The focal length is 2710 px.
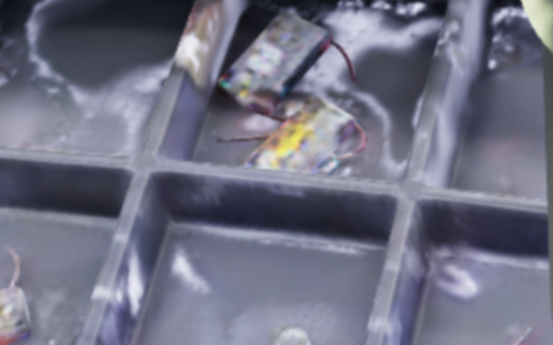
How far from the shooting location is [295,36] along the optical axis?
0.723 metres

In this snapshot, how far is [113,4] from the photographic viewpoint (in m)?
0.753

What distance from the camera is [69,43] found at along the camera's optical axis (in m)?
0.747

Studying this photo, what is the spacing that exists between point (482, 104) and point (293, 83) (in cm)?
5.1

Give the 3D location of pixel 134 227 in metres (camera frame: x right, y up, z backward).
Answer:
(-0.035, -0.014, -0.676)

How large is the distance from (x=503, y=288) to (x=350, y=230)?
42 mm

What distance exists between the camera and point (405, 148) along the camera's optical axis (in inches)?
27.40

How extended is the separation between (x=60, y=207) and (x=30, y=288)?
0.025 m

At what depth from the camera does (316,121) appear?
0.703 metres

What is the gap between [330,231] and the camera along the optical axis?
0.683m

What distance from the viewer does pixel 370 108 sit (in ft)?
2.317

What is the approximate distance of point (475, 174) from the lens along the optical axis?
687mm

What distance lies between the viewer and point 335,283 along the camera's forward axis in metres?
0.675

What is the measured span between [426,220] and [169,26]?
0.363 ft

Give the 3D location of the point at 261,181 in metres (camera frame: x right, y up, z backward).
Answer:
(-0.004, -0.002, -0.676)

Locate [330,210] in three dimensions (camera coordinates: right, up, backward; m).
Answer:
(0.014, -0.010, -0.676)
